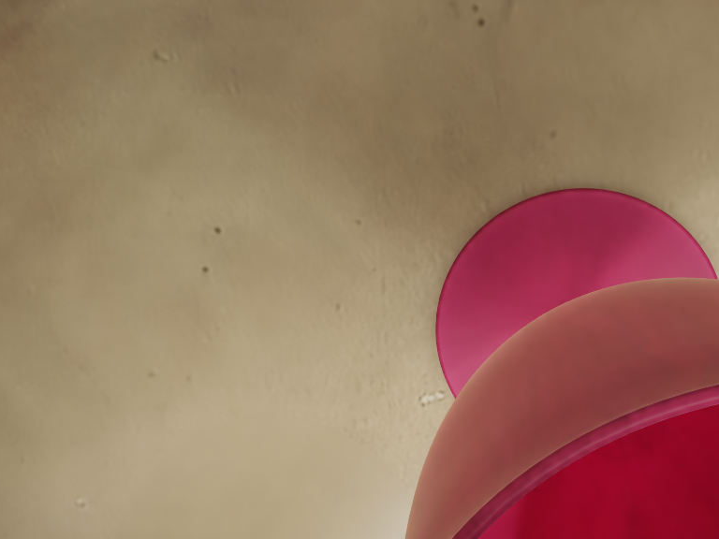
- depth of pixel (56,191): 25.2 centimetres
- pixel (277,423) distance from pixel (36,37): 12.1 centimetres
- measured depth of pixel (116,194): 25.0 centimetres
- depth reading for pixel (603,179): 23.7 centimetres
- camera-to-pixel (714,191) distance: 23.5 centimetres
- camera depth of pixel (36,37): 24.4 centimetres
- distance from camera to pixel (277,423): 25.9 centimetres
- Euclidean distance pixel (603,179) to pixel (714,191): 2.8 centimetres
